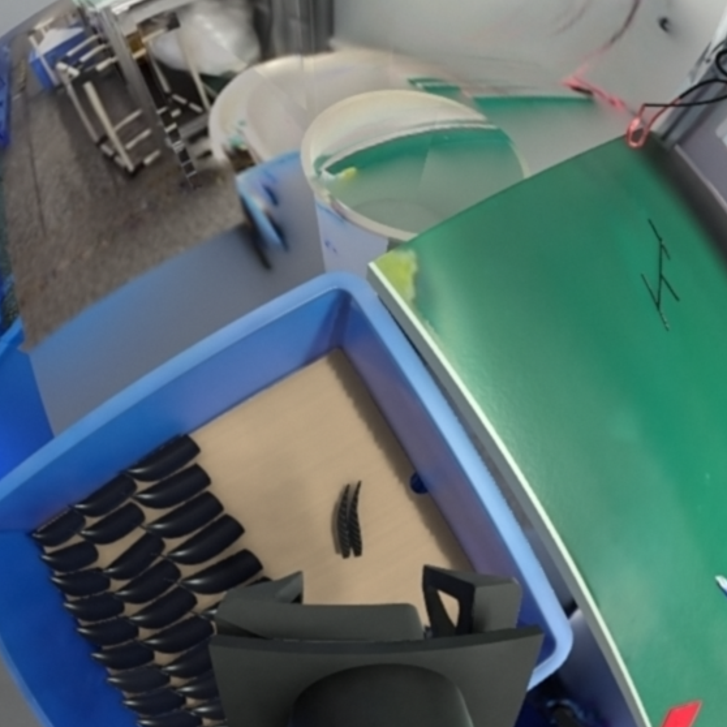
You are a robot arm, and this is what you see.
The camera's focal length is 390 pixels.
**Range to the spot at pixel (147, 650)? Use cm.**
33.0

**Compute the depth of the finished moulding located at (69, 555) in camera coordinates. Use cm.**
35.7

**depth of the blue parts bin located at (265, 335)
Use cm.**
33.0

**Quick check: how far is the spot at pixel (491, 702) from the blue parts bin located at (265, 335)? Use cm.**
30.6

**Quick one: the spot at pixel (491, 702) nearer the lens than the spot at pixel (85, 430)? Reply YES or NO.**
YES

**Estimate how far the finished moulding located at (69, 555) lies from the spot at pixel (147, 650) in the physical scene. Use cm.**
16.2

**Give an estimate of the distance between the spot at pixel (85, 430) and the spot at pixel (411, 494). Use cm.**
34.3

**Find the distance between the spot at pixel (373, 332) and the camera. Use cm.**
32.8

